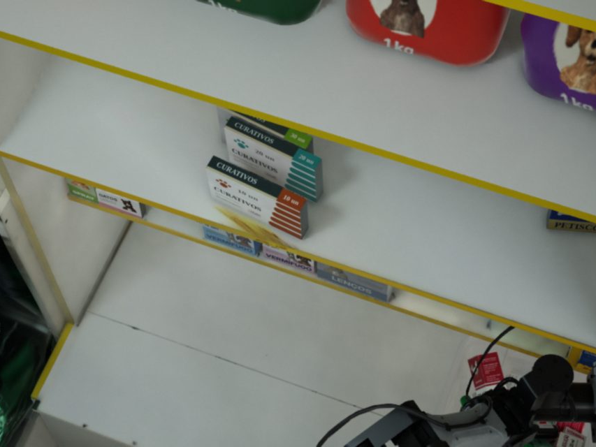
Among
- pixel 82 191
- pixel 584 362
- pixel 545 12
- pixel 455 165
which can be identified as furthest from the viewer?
pixel 82 191

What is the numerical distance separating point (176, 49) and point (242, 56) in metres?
0.08

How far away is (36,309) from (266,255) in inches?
20.37

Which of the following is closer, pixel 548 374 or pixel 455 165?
pixel 455 165

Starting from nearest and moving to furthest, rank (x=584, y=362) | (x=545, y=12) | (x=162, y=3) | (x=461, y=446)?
(x=545, y=12), (x=162, y=3), (x=461, y=446), (x=584, y=362)

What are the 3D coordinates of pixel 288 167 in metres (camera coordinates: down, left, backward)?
(-0.077, 0.012, -1.825)

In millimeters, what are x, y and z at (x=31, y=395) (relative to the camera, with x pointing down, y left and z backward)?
(313, 485, -2420)

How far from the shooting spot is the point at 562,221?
1821 mm

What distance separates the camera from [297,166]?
1809 millimetres

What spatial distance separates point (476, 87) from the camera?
1.56 meters

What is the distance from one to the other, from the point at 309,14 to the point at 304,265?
0.62 m

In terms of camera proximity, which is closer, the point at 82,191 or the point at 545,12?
the point at 545,12

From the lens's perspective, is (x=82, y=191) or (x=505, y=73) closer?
(x=505, y=73)

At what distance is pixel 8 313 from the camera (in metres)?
2.42

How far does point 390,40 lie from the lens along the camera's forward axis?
157.8cm

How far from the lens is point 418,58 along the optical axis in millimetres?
1587

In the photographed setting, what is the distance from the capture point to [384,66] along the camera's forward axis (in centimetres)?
158.3

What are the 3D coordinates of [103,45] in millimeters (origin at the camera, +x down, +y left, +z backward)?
(-215, 236, -1611)

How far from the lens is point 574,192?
4.903 ft

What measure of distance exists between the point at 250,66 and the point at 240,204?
0.31 meters

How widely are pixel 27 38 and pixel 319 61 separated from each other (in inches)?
14.08

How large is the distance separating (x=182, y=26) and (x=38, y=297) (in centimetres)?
85.3

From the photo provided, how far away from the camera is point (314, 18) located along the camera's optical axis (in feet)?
5.32
